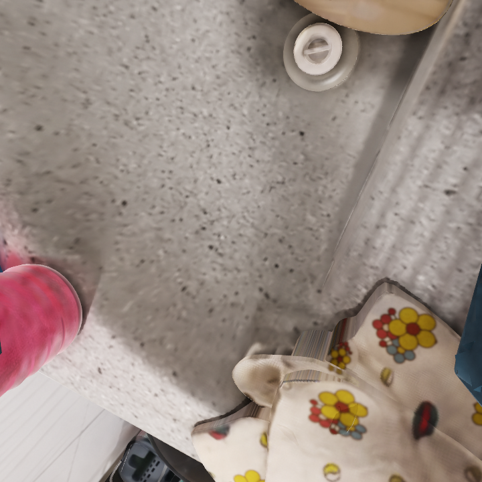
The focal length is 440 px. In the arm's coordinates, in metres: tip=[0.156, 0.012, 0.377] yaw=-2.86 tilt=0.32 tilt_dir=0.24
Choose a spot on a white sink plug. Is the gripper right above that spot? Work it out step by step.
White sink plug: pixel (323, 43)
Spot straight below the gripper: (351, 147)
Error right in the picture ≈ -0.031 m
Error up in the picture ≈ 0.076 m
Picture right, in the arm's axes = (cos(yaw), sin(yaw)) = (cos(-2.86), sin(-2.86)) = (-0.961, -0.278)
Picture up, in the arm's axes = (-sin(yaw), cos(yaw)) = (0.278, -0.961)
Move = error right × picture right + error up × picture up = -0.031 × (-0.961, -0.278) + 0.076 × (0.278, -0.961) = (0.051, -0.064) m
New position = tip + move = (0.156, 0.012) + (0.051, -0.064) = (0.207, -0.052) m
Length of the move = √(0.051² + (-0.064)²) = 0.082 m
Lined up (within 0.02 m)? 0.082 ≥ 0.02, so no
